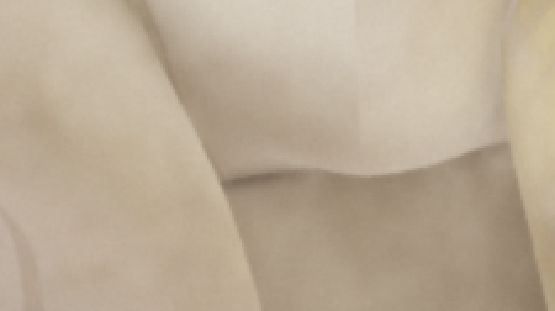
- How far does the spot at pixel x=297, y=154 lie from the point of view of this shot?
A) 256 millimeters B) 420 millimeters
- A
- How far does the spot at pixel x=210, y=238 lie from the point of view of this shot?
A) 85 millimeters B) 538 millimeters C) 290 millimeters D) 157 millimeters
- D
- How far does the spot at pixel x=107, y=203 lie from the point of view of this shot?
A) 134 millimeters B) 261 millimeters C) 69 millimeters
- A
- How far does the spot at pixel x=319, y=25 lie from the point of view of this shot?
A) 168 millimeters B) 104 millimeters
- A
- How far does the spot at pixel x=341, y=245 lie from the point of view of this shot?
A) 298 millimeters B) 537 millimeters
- A
